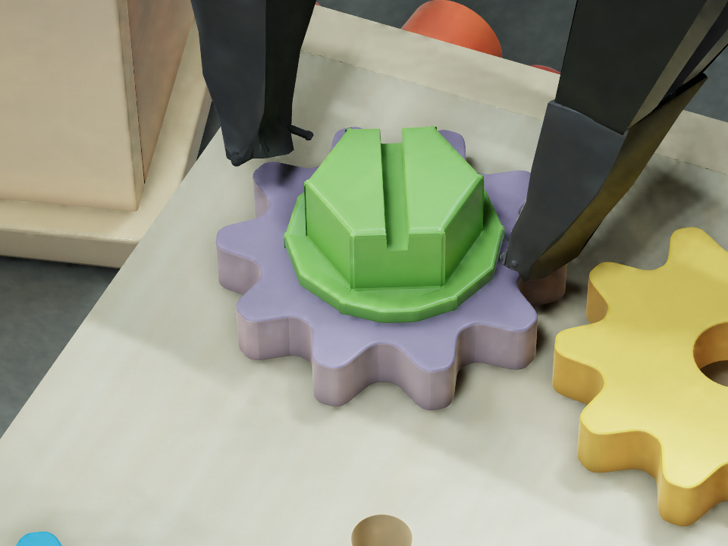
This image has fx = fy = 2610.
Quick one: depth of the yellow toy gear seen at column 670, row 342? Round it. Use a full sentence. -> Seen from the camera, the yellow toy gear seen at column 670, row 342 lies at a depth of 39cm.
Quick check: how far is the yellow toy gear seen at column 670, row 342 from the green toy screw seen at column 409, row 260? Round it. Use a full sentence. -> The distance separating the yellow toy gear seen at column 670, row 342 and the green toy screw seen at column 409, row 260 is roughly 4cm.
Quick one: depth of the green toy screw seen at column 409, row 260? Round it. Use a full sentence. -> The distance from the camera to the green toy screw seen at column 409, row 260 is 39cm.
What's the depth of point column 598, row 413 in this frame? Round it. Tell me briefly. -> The depth of point column 598, row 413 is 38cm.
